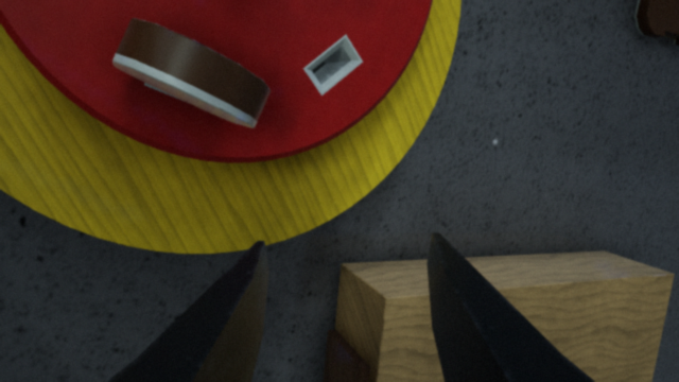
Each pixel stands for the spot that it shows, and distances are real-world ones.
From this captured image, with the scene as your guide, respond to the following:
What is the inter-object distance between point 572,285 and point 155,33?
8.93 inches

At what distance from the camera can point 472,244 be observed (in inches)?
10.57

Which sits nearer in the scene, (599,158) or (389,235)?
(389,235)

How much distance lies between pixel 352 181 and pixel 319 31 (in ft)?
0.213

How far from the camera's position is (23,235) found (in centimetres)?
18.0

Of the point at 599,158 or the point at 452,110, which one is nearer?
the point at 452,110

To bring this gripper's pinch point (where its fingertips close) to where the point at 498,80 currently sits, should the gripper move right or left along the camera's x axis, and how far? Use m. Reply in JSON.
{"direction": "right", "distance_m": 0.081}

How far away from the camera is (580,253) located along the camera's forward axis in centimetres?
29.9

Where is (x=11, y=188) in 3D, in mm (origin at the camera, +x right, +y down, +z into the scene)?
(-87, -1, 130)

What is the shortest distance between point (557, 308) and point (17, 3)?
0.239 metres

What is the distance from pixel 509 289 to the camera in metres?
0.221

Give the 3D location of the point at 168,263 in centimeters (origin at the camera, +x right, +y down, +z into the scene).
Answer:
(-7.1, 3.0, 20.3)

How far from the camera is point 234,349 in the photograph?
8.4 cm

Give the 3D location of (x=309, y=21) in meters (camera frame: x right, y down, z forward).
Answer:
(-0.007, -0.040, 0.116)

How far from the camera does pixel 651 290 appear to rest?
10.45 inches

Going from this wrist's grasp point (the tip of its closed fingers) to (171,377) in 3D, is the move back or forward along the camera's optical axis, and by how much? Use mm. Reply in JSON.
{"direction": "back", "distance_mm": 41}

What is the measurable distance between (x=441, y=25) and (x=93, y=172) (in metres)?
0.124

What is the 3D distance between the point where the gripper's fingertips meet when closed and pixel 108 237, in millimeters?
77

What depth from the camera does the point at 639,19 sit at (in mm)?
285

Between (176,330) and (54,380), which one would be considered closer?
(176,330)

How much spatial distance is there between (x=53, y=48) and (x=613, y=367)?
0.291m

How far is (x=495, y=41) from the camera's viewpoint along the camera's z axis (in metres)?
0.250

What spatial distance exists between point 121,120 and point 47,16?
0.023 metres

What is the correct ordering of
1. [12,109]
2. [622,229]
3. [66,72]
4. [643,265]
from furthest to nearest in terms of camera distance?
[622,229], [643,265], [12,109], [66,72]

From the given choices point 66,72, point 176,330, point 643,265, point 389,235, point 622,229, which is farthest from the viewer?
point 622,229

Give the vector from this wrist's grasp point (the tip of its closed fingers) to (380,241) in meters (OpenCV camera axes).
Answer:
(0.019, 0.012, 0.137)

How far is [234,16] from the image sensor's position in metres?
0.109
